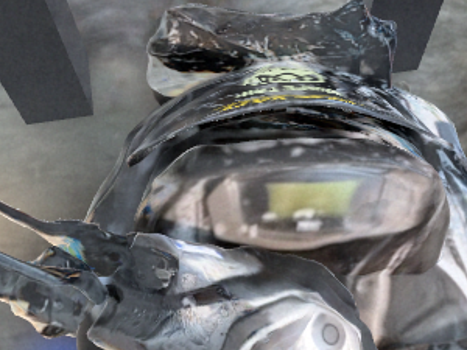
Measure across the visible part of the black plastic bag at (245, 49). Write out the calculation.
Real size ~ 27.4 cm
Edge pixels: (149, 56), (396, 39)
Size in pixels = sqrt((396 - 149)**2 + (56 - 39)**2) = 248 px
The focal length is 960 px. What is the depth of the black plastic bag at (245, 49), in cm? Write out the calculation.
Depth = focal length * real size / size in pixels = 960 * 27.4 / 248 = 106.1 cm
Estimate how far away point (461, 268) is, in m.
0.969
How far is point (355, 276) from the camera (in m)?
0.966
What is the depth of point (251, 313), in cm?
85.6
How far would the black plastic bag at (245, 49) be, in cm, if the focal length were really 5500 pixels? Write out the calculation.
Depth = focal length * real size / size in pixels = 5500 * 27.4 / 248 = 607.7 cm
